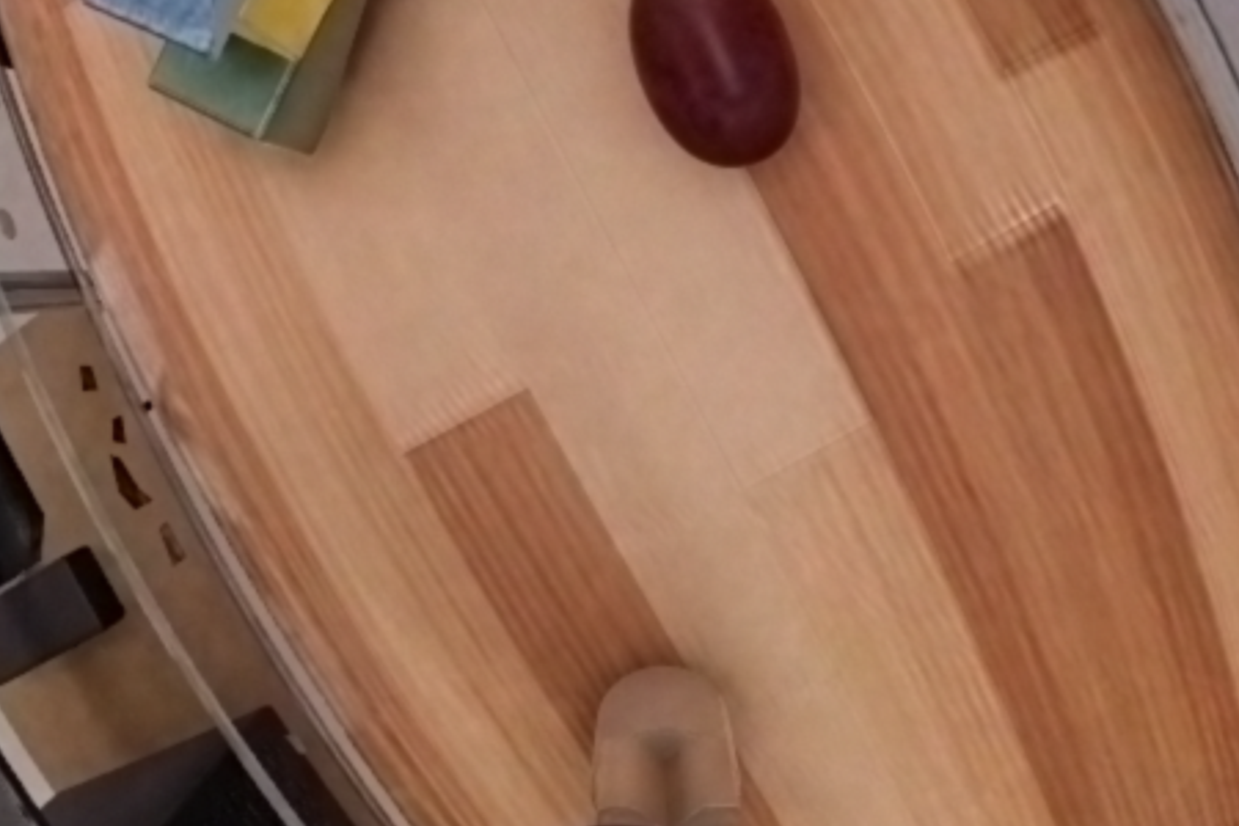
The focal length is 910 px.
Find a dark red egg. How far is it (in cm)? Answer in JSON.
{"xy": [692, 75], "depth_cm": 16.7}
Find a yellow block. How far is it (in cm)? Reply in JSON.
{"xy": [290, 6], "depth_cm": 13.7}
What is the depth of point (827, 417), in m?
0.186
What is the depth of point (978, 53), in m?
0.180
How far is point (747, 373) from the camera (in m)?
0.185
